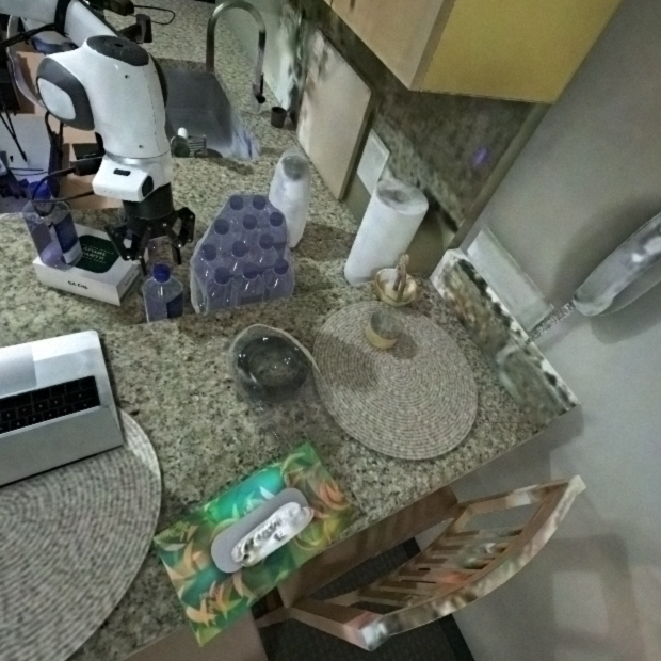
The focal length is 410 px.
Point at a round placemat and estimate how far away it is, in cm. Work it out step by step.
Location: (418, 371)
Endpoints: (366, 301), (431, 458)
Apparent size = sqrt((431 - 366)^2 + (458 - 301)^2) = 170 px
True size ≈ 36.8 cm
Distance = focal length * true size / apparent size = 410 * 36.8 / 170 = 88.8 cm
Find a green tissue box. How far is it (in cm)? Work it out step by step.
Location: (213, 581)
Endpoints: (222, 494), (280, 583)
Apparent size = sqrt((280 - 222)^2 + (583 - 494)^2) = 106 px
True size ≈ 12.9 cm
Distance = focal length * true size / apparent size = 410 * 12.9 / 106 = 49.9 cm
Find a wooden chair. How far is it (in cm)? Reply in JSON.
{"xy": [360, 548], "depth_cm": 91.0}
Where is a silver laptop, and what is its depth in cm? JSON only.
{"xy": [36, 400], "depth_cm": 60.8}
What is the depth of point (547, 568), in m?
0.983
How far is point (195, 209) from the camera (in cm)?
113.7
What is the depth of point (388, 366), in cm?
85.3
